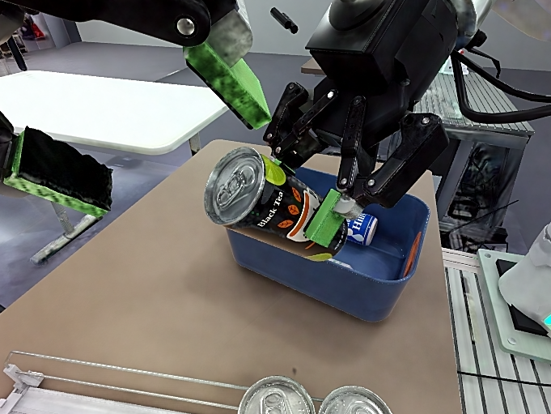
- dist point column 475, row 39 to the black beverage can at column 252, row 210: 20.6 centimeters
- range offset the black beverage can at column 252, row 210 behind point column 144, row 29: 10.3 centimeters
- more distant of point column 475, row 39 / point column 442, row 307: point column 442, row 307
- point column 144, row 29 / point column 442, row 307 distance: 48.5 centimeters
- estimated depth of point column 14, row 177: 10.9 centimeters
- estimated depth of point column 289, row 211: 19.4 centimeters
